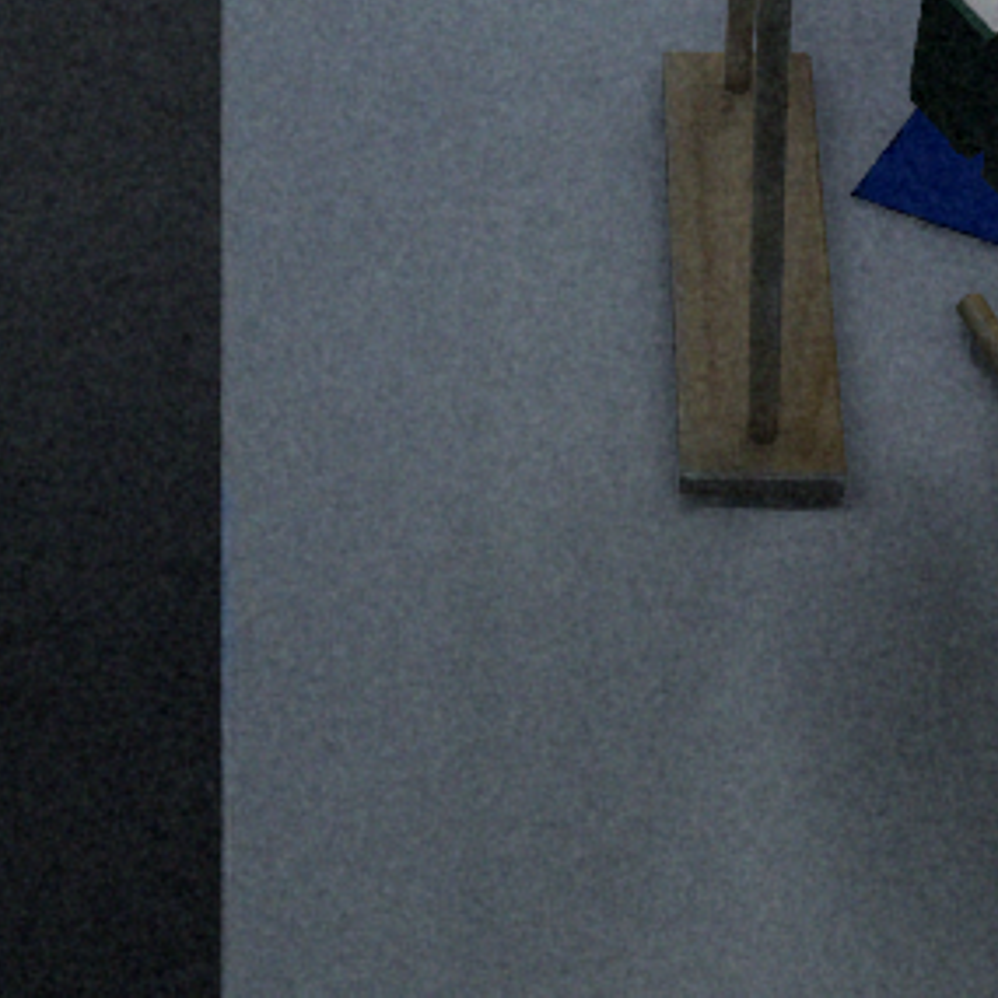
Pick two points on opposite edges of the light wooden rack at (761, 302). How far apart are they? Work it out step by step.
Real size ≈ 8.0 cm
Edge pixels: (668, 194), (822, 185)
Apparent size = √((822 − 668)² + (194 − 185)²) = 154 px
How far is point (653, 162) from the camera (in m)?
2.18
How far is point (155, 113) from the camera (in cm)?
340.6
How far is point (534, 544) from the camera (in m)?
1.96
